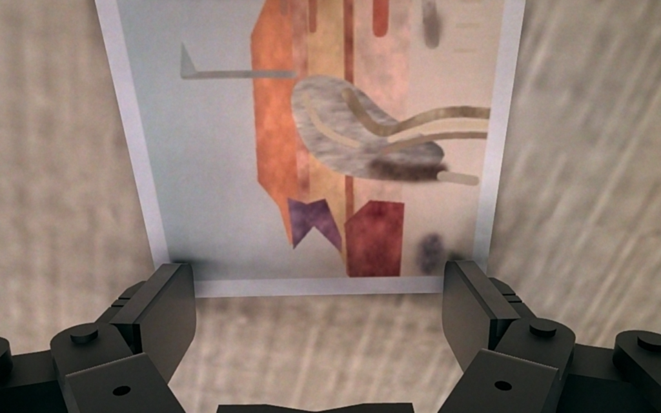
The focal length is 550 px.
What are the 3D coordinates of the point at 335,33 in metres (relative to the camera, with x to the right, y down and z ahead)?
(0.001, -0.038, 0.121)

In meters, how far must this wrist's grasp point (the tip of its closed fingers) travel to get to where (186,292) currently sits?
0.036

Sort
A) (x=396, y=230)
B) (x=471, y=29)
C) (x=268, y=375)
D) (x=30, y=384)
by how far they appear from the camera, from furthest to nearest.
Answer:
(x=268, y=375)
(x=396, y=230)
(x=471, y=29)
(x=30, y=384)

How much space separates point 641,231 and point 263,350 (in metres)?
0.115

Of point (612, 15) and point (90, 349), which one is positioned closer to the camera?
point (90, 349)

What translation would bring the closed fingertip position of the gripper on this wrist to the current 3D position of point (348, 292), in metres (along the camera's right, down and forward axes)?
(0.008, 0.001, 0.002)

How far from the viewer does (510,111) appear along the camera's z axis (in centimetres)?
13.4

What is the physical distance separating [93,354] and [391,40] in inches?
3.44

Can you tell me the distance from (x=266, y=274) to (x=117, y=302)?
39 millimetres

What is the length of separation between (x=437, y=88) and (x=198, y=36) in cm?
5.5

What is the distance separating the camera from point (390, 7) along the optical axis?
11.9 centimetres

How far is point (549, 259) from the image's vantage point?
0.514 feet

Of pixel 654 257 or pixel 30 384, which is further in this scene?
pixel 654 257

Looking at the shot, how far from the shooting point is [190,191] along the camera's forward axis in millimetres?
140

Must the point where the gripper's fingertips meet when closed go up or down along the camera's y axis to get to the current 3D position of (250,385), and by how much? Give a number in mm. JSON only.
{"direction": "down", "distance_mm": 34}

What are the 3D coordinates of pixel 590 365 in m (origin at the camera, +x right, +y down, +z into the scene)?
(0.049, 0.030, 0.105)

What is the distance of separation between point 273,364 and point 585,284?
0.320 ft

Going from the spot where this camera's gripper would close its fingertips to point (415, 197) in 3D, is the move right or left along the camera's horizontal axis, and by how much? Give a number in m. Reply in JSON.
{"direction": "right", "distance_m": 0.025}

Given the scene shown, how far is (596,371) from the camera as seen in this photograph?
4.05 inches

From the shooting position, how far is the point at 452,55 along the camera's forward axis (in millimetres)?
124

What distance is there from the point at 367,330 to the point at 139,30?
0.343ft

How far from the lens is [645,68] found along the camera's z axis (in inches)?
5.10

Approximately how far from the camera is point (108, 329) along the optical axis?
0.109 m

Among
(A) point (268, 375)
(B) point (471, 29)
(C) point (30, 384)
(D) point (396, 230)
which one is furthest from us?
(A) point (268, 375)

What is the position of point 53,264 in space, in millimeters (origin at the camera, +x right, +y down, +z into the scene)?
(-77, 16, 155)

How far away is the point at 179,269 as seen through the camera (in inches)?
5.56

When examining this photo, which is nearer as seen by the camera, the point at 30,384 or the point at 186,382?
the point at 30,384
